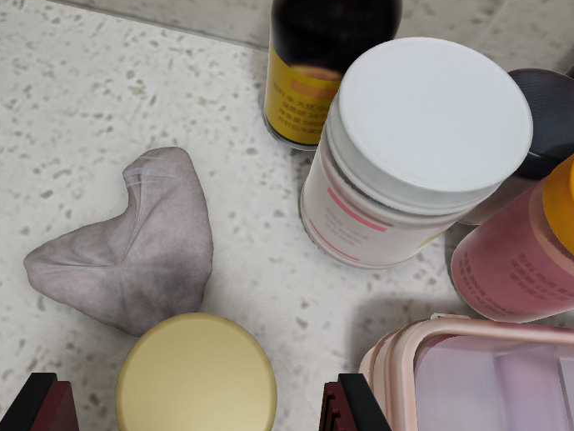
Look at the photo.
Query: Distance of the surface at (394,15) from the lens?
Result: Roughly 247 mm.
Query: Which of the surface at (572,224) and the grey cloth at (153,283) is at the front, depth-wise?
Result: The surface at (572,224).
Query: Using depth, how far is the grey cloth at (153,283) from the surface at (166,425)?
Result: Roughly 186 mm.
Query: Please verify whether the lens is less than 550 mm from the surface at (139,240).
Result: Yes.
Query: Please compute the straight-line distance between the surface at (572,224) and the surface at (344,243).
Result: Roughly 110 mm.
